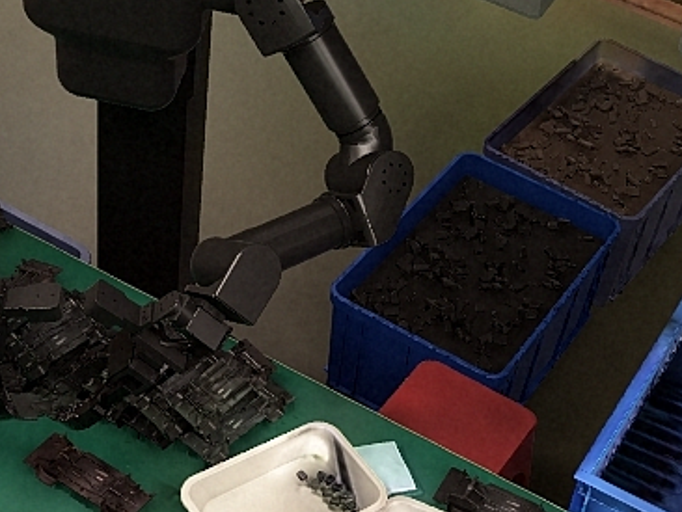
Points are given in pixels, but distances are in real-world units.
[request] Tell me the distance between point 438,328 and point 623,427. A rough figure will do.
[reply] about 0.9 m
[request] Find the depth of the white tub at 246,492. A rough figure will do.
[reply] about 2.3 m
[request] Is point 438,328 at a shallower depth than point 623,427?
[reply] no
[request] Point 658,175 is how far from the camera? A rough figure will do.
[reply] about 3.7 m
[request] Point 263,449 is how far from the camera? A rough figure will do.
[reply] about 2.3 m
